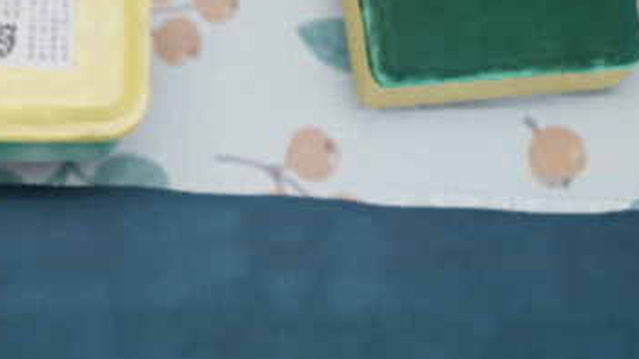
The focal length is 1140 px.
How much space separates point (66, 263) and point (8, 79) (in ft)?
0.294

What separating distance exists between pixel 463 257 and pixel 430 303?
0.023m

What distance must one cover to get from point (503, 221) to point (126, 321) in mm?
154

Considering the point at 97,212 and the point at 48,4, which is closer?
the point at 48,4

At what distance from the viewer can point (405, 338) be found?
1.451ft

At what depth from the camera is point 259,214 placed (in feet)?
1.460

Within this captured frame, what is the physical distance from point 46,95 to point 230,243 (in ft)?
0.345

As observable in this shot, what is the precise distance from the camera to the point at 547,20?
0.451m

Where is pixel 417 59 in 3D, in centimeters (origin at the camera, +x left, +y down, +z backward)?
(-3.7, -4.6, -43.8)

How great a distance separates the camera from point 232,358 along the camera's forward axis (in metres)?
0.429

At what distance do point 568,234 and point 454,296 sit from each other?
0.054m

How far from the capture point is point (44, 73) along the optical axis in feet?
1.207

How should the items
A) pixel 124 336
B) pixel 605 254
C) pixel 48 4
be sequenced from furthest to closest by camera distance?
pixel 605 254 > pixel 124 336 > pixel 48 4

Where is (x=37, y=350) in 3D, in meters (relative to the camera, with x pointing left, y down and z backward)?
(0.105, 0.064, -0.418)

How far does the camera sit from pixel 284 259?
44.2 cm

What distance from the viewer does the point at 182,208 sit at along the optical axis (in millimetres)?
440

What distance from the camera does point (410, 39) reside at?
0.440 meters

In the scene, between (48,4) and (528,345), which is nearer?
(48,4)

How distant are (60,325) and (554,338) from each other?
190 millimetres

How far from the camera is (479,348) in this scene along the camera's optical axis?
0.446 m

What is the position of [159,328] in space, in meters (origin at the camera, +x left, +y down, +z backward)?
(0.060, 0.056, -0.427)

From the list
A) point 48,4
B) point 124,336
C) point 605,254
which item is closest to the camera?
point 48,4

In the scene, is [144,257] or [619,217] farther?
[619,217]
